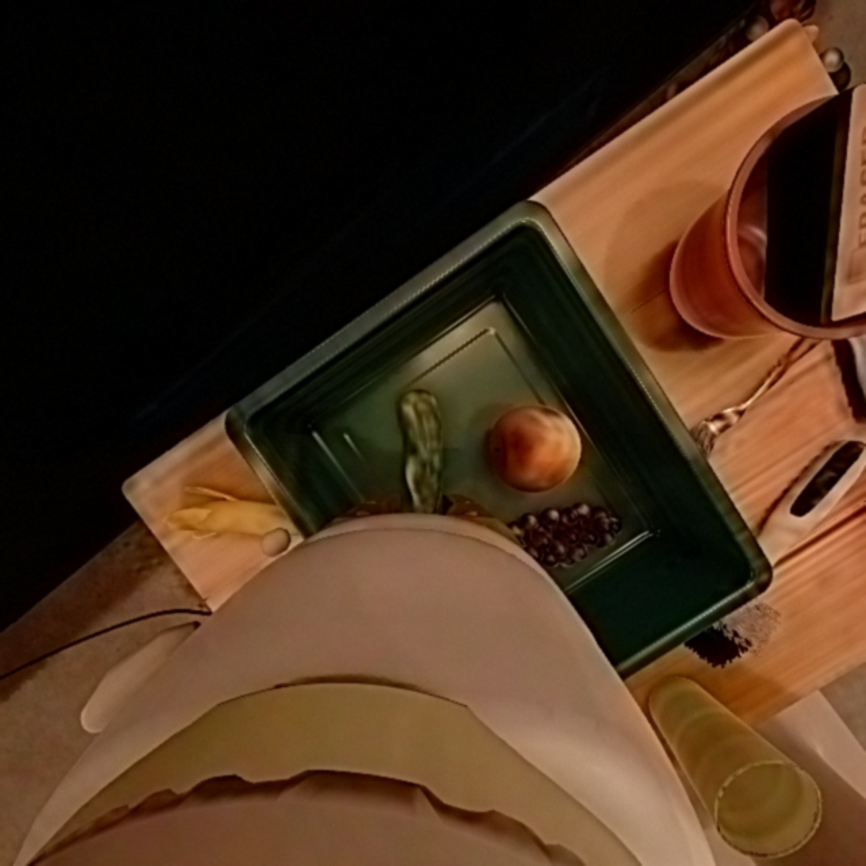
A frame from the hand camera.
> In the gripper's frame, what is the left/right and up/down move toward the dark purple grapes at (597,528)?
The alignment correction needed for the dark purple grapes at (597,528) in the gripper's own frame is 0.159 meters right and 0.032 meters down.
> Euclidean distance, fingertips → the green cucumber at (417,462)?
The green cucumber at (417,462) is 0.045 meters away.
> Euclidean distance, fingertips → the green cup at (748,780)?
The green cup at (748,780) is 0.395 meters away.
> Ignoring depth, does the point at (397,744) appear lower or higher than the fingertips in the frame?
In the frame, the point at (397,744) appears lower than the fingertips.
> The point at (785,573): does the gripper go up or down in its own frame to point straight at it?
For pointing at the point at (785,573), the required vertical shift in the end effector's frame is down.
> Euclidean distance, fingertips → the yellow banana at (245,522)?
The yellow banana at (245,522) is 0.172 meters away.
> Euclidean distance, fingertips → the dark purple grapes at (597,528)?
The dark purple grapes at (597,528) is 0.168 meters away.
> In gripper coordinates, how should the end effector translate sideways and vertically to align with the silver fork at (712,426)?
To center the silver fork at (712,426) on the tool axis, the gripper moves 0.288 meters right and 0.061 meters up.
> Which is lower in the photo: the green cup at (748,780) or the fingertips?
In the photo, the green cup at (748,780) appears lower than the fingertips.
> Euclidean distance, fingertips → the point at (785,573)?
The point at (785,573) is 0.395 meters away.
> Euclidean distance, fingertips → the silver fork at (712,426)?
The silver fork at (712,426) is 0.302 meters away.
